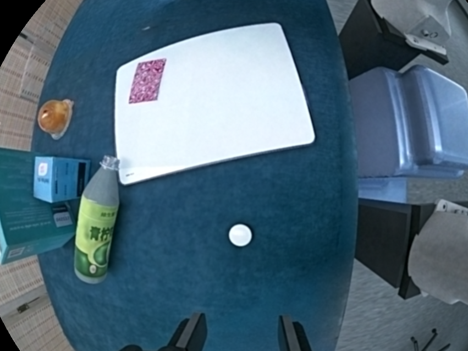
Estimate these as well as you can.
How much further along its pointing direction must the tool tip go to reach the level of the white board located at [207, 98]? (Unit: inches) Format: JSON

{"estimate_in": 5.6}

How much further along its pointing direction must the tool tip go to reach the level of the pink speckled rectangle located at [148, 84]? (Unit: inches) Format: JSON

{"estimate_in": 5.6}

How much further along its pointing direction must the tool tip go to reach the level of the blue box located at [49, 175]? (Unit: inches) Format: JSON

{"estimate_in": 2.6}

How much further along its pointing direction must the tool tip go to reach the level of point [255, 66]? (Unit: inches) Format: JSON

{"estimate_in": 5.6}

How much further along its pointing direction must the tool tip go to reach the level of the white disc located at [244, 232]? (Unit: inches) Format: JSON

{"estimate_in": 5.5}

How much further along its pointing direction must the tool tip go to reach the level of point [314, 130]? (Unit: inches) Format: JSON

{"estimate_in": 5.7}

